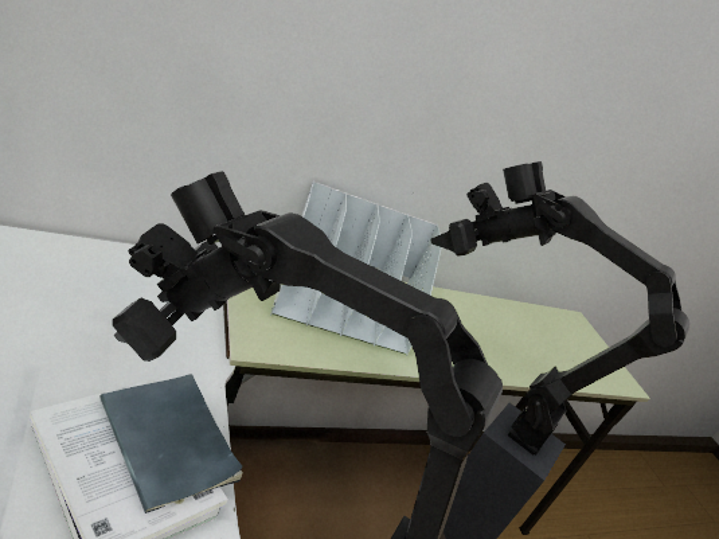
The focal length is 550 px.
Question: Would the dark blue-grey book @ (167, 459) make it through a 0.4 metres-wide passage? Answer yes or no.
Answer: Yes.

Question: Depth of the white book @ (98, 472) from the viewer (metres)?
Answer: 0.773 metres.

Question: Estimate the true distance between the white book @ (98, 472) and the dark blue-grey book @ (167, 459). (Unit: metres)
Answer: 0.090 metres.

